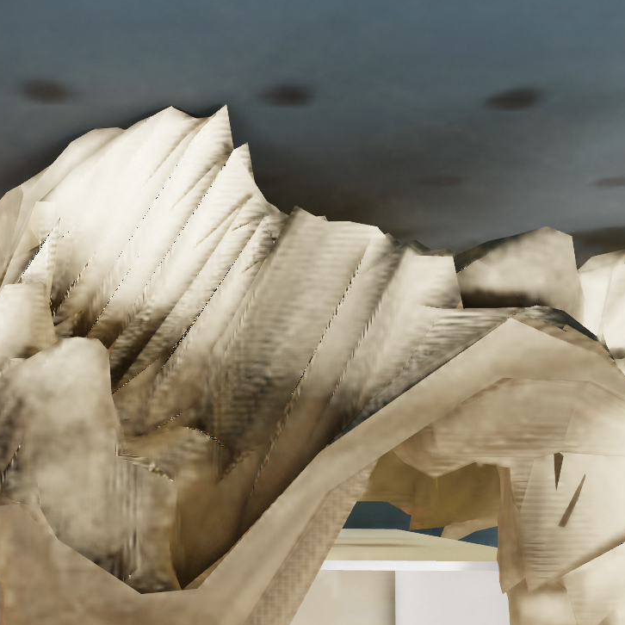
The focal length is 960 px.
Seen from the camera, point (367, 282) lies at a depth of 8.3 centimetres.
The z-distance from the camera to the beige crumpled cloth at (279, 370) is 8.9 centimetres.
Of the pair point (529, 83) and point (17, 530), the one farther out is point (529, 83).
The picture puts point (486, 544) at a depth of 21.0 centimetres.
